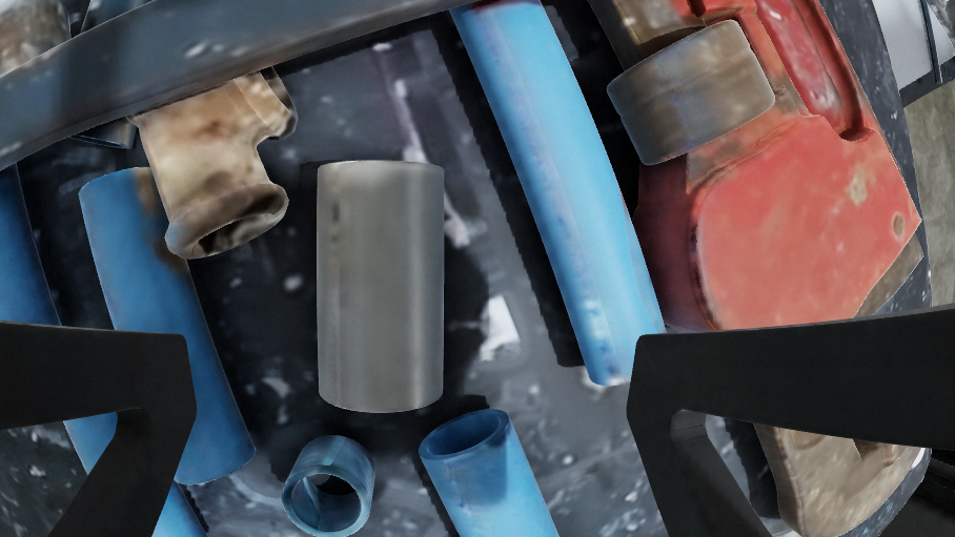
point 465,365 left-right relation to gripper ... right
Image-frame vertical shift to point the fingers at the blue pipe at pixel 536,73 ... up
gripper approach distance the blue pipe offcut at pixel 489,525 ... 0.016 meters
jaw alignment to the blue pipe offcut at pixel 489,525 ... 0.017 meters right, then 0.044 meters down
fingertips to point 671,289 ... 0.063 meters
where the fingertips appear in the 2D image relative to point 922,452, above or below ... above
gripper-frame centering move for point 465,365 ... 0.013 meters right, then 0.017 meters down
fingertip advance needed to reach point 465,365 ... 0.043 meters
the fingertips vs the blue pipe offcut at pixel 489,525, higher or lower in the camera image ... higher
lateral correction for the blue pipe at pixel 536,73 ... 0.026 meters right
